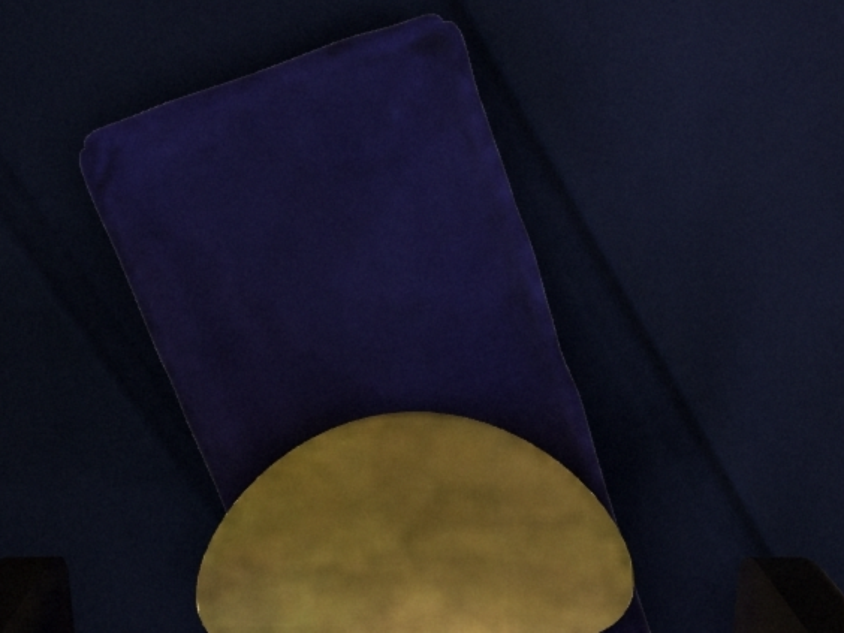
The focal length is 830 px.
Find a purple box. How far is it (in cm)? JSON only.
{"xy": [271, 322], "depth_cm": 10.4}
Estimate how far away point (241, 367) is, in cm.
10.6
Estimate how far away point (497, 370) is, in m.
0.106
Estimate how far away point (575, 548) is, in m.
0.100
